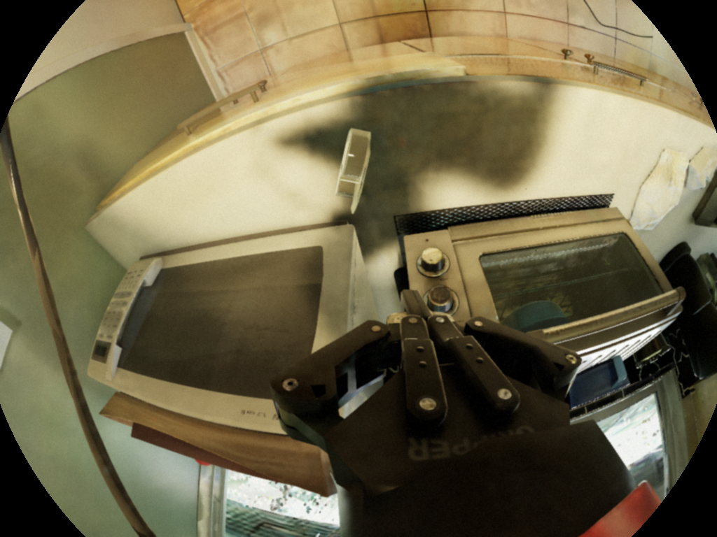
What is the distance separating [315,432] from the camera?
70 millimetres

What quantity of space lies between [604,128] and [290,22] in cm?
114.2

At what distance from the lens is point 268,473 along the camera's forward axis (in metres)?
0.216

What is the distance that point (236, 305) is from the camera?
315mm

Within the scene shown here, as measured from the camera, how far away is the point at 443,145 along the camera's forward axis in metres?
0.301

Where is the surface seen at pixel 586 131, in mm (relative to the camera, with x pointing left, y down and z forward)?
(-330, -198, 244)

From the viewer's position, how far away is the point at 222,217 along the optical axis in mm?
397

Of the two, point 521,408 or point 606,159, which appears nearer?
point 521,408

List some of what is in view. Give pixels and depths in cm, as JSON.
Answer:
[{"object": "clear tape pack", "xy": [359, 143], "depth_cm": 25.8}]

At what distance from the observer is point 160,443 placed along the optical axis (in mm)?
289

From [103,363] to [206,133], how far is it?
435 millimetres

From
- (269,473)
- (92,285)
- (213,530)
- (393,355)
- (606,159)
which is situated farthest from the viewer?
(213,530)

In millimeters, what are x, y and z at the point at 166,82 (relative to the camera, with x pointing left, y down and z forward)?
(710, -689, 616)

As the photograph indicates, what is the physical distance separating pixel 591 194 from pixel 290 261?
0.519 metres

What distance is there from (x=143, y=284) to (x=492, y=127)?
2.045 ft

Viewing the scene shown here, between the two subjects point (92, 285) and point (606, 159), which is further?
point (92, 285)

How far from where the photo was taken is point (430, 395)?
0.068 meters

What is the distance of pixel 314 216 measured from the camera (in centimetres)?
40.1
